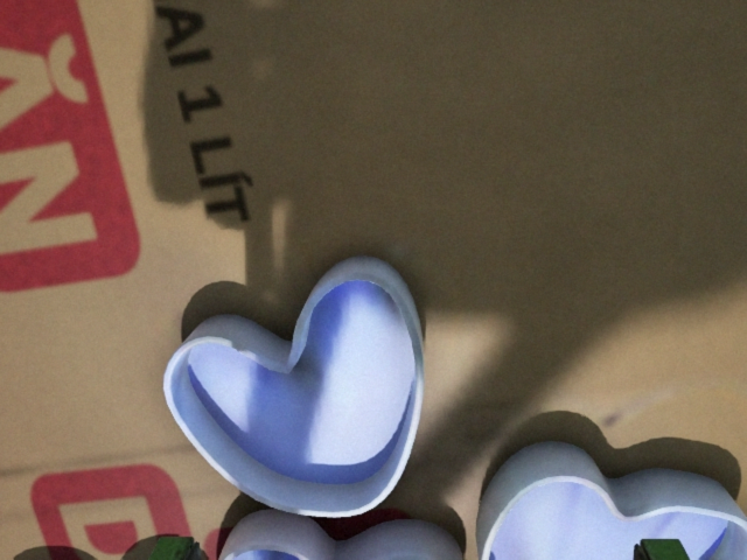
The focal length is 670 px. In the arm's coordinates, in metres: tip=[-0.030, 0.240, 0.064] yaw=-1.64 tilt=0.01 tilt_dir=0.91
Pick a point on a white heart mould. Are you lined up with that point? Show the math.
White heart mould: pixel (270, 396)
Spot straight below the gripper: (412, 432)
Offset right in the image ≈ -0.044 m
Offset up in the image ≈ 0.006 m
Image right, in the arm's axes = (cos(yaw), sin(yaw)) = (cos(-1.64), sin(-1.64)) = (-0.069, -0.998)
Image up, in the arm's axes = (-sin(yaw), cos(yaw)) = (0.998, -0.069)
Move = offset right × image right + offset up × image up = -0.044 × (-0.069, -0.998) + 0.006 × (0.998, -0.069) = (0.009, 0.043) m
New position = tip + move = (-0.030, 0.240) + (0.009, 0.043) = (-0.021, 0.283) m
Length of the move = √(0.009² + 0.043²) = 0.044 m
Lined up (within 0.02 m)? 0.044 ≥ 0.02, so no
